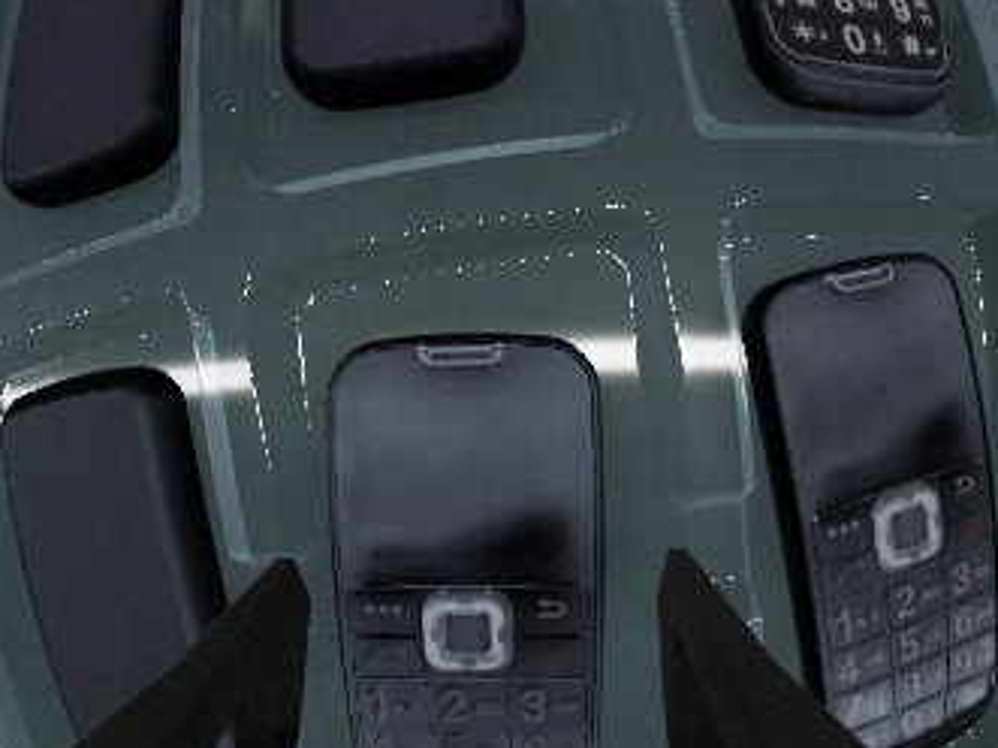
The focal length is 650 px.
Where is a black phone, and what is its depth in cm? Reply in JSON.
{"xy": [456, 704], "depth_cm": 12.5}
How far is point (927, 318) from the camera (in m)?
0.12
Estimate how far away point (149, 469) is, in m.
0.12
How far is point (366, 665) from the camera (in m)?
0.12
